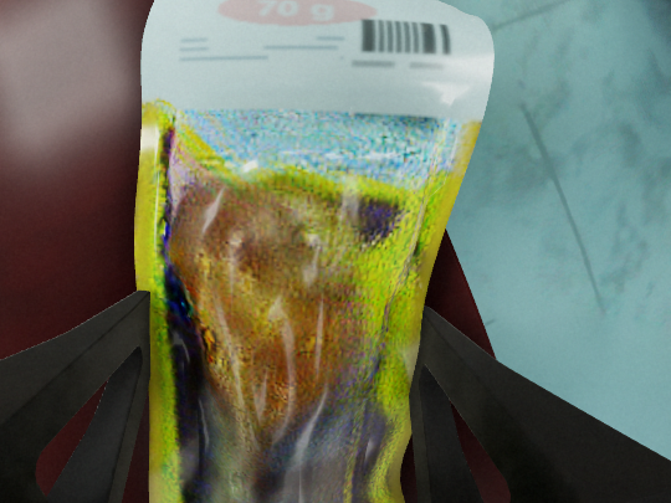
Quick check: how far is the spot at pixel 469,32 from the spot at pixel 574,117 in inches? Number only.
37.8
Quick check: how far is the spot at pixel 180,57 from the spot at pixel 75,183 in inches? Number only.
1.7
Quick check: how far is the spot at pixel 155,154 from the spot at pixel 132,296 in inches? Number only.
1.3
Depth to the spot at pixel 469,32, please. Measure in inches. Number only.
4.2
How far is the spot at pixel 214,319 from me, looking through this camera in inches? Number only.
3.9
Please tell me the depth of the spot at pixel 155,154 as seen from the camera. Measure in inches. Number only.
4.1
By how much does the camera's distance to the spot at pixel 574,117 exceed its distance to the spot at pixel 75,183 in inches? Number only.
31.5
